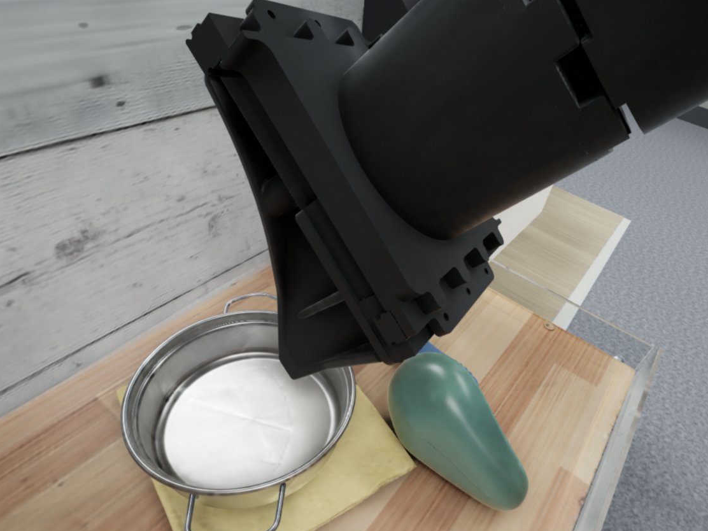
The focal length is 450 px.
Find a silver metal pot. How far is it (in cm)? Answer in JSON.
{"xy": [240, 455], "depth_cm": 21.1}
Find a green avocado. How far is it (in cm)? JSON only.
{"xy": [433, 426], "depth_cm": 20.4}
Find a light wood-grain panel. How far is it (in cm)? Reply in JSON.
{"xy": [600, 261], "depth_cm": 61.2}
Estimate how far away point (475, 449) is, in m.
0.202
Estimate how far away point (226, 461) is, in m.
0.207
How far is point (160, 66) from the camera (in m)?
0.199
